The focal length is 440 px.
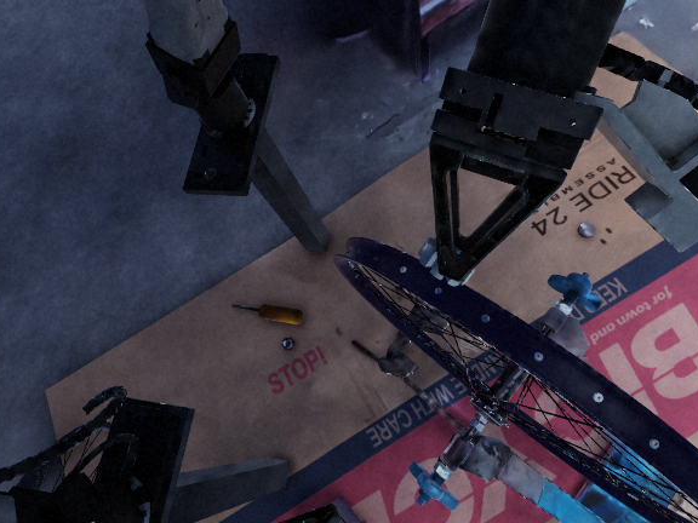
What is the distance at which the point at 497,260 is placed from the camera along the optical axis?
2.864 feet

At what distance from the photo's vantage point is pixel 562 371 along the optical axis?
290mm

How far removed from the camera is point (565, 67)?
7.41 inches

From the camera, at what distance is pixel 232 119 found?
0.537m

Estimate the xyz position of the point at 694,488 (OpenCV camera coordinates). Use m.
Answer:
(0.219, 0.144, 0.277)

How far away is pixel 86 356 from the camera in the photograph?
0.998 metres

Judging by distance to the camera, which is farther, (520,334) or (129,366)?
(129,366)

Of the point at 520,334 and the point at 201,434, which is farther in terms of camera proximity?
the point at 201,434

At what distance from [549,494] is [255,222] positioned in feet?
2.534

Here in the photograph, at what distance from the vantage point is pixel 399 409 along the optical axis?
816 millimetres

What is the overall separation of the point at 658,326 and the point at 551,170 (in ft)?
2.468

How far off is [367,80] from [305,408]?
792 millimetres

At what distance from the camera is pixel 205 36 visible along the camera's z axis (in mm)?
405

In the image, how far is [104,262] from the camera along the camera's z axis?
1.078 metres

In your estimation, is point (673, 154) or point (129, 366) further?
point (129, 366)

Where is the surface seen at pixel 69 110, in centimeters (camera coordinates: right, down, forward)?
(-81.1, -43.8, 128.7)

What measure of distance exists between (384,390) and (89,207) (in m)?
0.892
